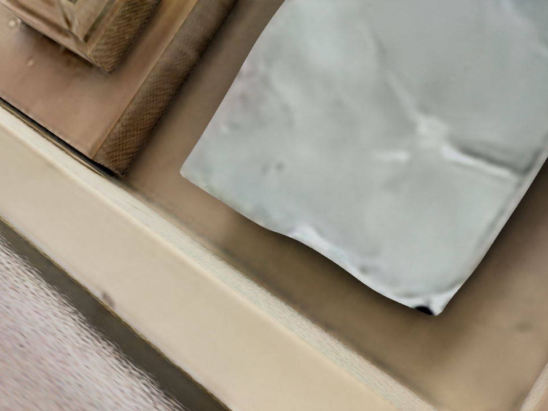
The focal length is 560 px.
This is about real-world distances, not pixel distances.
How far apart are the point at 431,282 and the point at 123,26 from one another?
10.9 cm

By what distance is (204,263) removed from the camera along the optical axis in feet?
0.406

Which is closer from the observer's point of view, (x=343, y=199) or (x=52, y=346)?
(x=52, y=346)

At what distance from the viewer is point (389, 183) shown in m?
0.129

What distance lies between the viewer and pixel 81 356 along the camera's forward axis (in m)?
0.091

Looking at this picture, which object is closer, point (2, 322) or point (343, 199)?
point (2, 322)

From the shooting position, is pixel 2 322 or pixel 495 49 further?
pixel 495 49

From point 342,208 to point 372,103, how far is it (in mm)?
27

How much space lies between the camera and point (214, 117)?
14.3cm

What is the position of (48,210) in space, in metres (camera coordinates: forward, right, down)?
(0.133, -0.053, 0.001)

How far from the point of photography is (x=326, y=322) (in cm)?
14.6

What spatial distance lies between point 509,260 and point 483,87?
0.140ft

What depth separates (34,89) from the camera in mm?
172

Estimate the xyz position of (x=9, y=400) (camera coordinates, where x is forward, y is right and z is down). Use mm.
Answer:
(67, -31, 23)

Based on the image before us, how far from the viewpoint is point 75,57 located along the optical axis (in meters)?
0.171

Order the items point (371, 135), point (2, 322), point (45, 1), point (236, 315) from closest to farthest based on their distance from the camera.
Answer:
point (2, 322) → point (236, 315) → point (371, 135) → point (45, 1)

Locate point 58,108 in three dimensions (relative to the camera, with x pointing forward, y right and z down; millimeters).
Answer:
(168, -64, -29)

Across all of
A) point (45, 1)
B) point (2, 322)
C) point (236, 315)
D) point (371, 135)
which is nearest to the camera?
point (2, 322)

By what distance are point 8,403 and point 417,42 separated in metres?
0.114

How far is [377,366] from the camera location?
0.459 ft

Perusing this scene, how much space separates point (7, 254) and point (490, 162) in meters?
0.106

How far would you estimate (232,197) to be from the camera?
0.450ft

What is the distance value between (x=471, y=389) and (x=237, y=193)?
0.240ft
